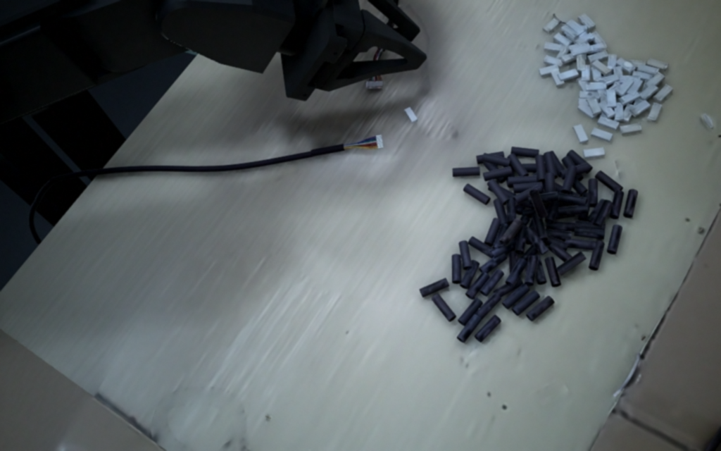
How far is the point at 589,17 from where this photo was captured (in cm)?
63.2

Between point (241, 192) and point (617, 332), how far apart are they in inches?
11.65

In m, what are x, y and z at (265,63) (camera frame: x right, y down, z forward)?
(-0.063, -0.108, 0.523)

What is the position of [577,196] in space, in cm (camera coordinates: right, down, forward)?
(15.2, -2.1, 54.8)

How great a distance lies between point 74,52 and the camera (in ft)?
1.669

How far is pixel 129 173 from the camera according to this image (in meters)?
0.635

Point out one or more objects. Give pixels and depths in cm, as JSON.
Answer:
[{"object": "black cable", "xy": [237, 166], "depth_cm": 61.4}]

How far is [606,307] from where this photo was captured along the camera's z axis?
0.525 meters

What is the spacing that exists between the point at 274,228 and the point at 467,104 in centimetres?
18.0

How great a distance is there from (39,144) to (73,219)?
1.366 feet

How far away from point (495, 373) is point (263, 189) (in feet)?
0.744

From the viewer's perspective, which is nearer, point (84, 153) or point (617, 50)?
point (617, 50)

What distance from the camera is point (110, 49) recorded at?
0.502m

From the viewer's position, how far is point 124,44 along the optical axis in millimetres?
500

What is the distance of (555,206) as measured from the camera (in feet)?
1.806

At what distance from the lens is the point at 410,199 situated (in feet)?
1.917

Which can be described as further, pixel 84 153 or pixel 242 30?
pixel 84 153

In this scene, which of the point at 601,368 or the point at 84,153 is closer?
the point at 601,368
